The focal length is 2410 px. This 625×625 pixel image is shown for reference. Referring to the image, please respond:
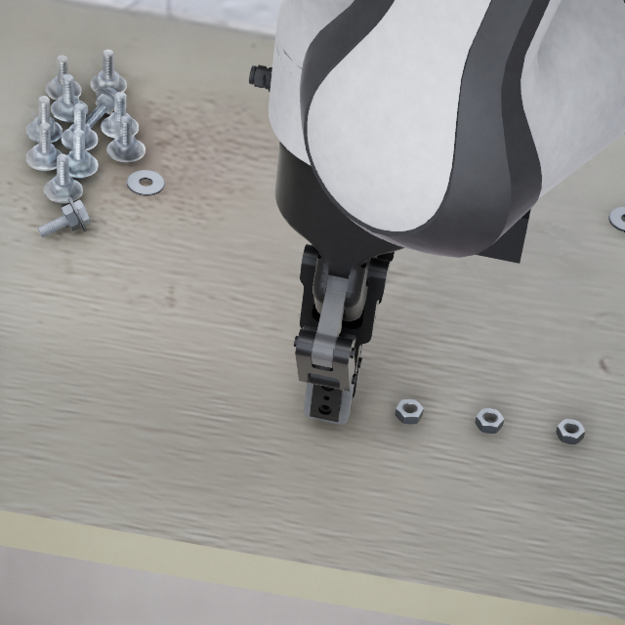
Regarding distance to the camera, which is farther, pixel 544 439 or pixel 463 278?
pixel 463 278

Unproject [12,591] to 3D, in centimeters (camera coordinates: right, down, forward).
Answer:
(-22.4, 20.8, 180.0)

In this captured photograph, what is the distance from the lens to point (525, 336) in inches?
48.33

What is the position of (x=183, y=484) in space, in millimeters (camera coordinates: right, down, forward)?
(-61, 81, 1130)

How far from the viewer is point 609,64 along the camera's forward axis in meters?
0.897

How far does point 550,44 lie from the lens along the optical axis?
2.876 ft

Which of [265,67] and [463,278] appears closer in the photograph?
[265,67]

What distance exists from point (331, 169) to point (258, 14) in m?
0.533

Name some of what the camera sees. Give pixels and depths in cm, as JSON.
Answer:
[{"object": "loose nut", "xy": [573, 427], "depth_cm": 117.6}]

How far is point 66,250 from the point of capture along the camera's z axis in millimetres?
1245

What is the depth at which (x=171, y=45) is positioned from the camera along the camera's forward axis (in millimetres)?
1384

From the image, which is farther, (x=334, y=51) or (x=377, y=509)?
(x=377, y=509)

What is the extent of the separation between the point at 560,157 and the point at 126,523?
32.2 centimetres

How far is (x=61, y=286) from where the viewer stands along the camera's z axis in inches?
48.18

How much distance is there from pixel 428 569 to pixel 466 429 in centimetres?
9.5

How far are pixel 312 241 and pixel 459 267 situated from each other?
216 millimetres

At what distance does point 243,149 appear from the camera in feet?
4.328

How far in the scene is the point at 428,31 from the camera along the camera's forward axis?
0.840m
